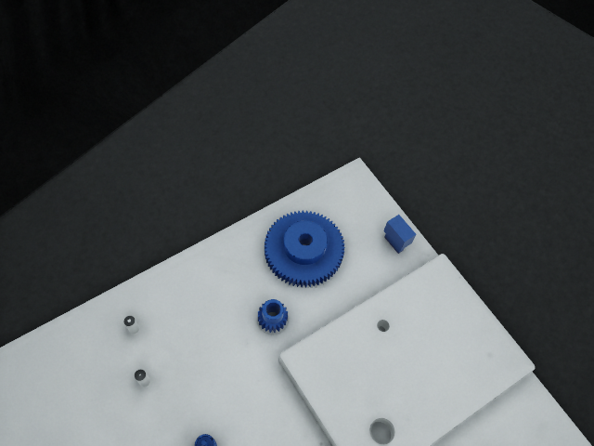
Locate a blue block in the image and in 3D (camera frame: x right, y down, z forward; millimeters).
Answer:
(405,236), at (82, 10, 463)

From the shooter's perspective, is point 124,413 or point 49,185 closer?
point 124,413

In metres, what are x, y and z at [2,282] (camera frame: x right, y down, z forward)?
(-0.224, 0.045, 0.463)

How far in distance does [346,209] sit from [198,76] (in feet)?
0.634

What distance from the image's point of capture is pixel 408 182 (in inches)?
20.64

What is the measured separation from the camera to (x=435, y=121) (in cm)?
55.7

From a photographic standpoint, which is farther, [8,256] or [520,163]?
[520,163]

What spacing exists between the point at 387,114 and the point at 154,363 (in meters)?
0.298

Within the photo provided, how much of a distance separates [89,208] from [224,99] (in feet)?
0.509

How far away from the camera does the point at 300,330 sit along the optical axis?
452 millimetres

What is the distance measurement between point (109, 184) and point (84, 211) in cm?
3.0

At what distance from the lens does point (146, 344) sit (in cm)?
44.1

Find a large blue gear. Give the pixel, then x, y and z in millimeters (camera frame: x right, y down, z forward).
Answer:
(293, 239), at (-2, 12, 464)

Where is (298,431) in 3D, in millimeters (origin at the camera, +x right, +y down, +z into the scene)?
(1, 143, 418)

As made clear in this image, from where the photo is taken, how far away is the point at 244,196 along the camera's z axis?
0.509m

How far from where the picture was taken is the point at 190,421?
1.371 ft

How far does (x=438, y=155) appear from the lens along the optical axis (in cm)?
53.9

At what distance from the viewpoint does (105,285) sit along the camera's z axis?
18.37 inches

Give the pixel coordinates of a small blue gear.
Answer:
(279, 322)

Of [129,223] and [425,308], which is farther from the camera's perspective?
[129,223]
